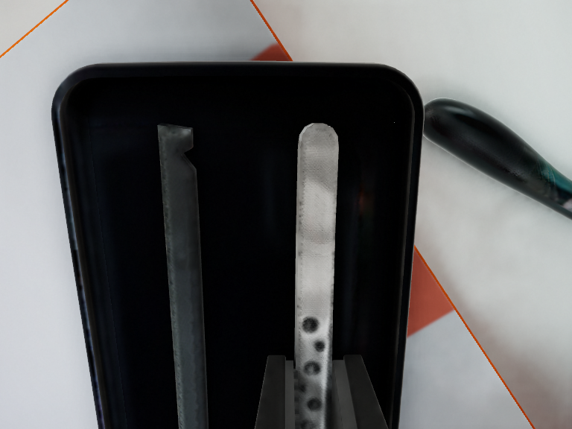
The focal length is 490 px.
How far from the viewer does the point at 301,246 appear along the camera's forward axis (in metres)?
0.11

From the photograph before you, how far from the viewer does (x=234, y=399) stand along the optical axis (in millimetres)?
135

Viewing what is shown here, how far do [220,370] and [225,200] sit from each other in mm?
48

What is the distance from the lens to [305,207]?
111 millimetres

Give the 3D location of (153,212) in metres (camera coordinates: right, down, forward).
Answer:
(-0.032, 0.000, 0.117)

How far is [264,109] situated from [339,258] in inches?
1.61

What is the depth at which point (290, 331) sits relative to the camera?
12.8cm

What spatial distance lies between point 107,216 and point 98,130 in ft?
0.07

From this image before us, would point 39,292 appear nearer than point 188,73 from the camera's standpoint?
No

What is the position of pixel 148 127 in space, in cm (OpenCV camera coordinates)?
(-3.1, -2.0, 11.1)

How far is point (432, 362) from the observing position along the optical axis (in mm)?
133

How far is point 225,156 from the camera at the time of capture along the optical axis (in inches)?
4.46

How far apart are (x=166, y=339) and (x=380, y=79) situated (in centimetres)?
8.4

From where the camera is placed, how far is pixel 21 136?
4.44 inches

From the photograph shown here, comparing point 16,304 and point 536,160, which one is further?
point 536,160

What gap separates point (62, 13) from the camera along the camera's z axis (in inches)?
4.11
